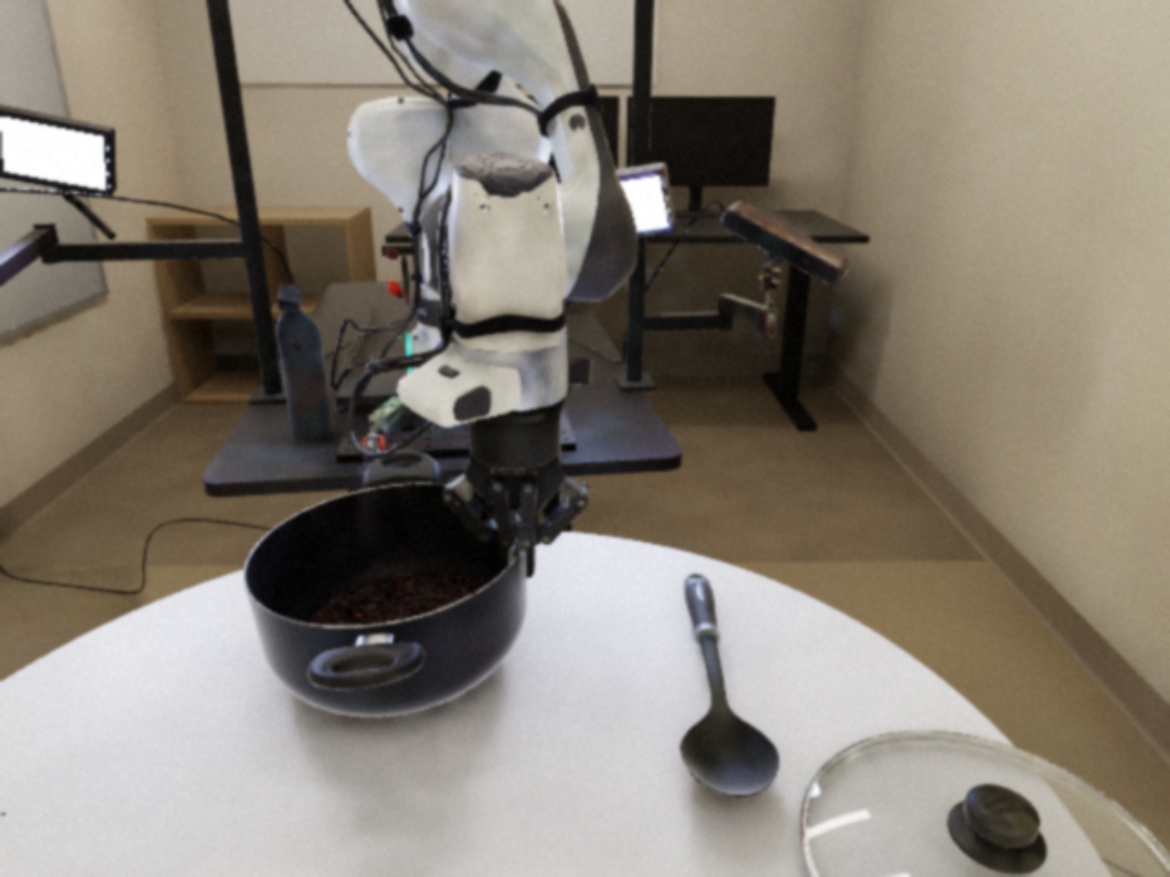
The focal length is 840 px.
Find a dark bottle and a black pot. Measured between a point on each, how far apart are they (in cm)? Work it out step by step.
Dark bottle: pixel (291, 335), depth ≈ 106.7 cm
Black pot: pixel (306, 581), depth ≈ 83.3 cm
Offset across the image ≈ 28.9 cm
Depth offset = 106.7 - 83.3 = 23.4 cm
Total distance = √(offset across the image² + depth offset²) = √(28.9² + 23.4²) = 37.2 cm
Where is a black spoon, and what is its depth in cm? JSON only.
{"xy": [708, 757], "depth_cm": 66.5}
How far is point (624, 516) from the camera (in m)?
2.616
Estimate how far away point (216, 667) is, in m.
0.771
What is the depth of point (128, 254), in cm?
117.9
